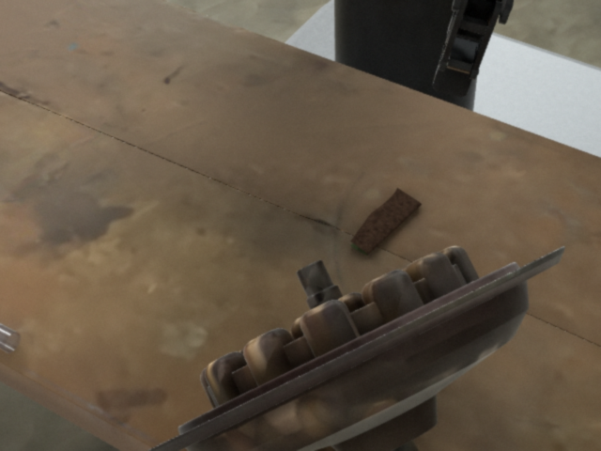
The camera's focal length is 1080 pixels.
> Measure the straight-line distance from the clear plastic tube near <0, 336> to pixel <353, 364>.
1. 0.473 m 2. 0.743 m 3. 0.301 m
3
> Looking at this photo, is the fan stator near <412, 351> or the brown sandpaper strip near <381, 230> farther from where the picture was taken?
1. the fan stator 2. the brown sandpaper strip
2
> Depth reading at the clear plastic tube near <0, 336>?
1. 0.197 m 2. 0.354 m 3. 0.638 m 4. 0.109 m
3
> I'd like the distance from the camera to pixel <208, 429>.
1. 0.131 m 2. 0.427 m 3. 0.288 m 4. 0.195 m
2
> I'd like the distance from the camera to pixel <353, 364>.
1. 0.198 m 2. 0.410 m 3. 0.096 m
2
